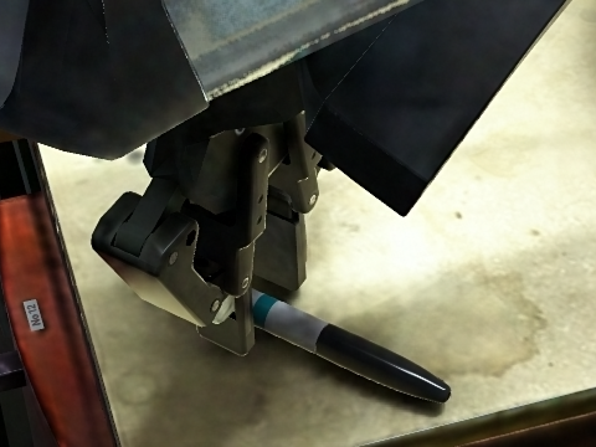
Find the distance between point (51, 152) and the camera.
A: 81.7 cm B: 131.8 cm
A
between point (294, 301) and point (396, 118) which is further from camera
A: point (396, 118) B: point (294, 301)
B
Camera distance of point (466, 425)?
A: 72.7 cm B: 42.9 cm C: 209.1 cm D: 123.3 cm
A
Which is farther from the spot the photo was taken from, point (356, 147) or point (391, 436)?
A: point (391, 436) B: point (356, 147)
A
